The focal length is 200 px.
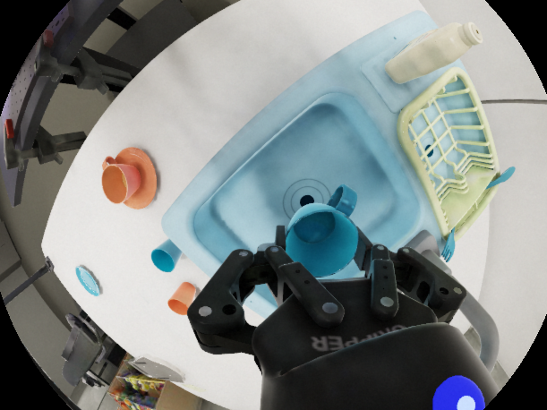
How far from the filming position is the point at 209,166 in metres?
0.16

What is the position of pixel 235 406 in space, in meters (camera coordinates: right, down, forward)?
(-0.192, 0.970, 0.600)

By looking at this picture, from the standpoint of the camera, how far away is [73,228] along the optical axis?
0.987 feet

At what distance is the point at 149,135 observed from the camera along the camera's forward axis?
0.800 feet

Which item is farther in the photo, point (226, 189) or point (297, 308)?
point (226, 189)

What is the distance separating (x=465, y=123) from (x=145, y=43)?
46.64 inches

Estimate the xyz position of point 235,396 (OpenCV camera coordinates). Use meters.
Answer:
(-0.155, 0.761, 0.530)

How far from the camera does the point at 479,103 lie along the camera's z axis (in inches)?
4.66

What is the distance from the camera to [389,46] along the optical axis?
0.396 ft

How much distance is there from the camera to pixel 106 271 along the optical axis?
0.33m

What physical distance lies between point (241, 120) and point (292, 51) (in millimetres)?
117

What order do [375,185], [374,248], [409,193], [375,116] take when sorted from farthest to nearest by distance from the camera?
[375,185] → [409,193] → [375,116] → [374,248]

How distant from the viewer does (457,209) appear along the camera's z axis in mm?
178

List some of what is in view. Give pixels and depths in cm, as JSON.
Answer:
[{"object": "cream toy soap bottle", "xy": [429, 46], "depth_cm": 6.9}, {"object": "orange cup", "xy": [117, 192], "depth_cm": 24.6}, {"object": "blue cup", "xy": [326, 234], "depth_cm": 18.5}]

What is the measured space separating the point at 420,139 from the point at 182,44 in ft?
1.16

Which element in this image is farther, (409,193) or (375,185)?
(375,185)

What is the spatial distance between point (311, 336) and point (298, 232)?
12.6cm

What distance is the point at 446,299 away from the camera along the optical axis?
2.51 inches
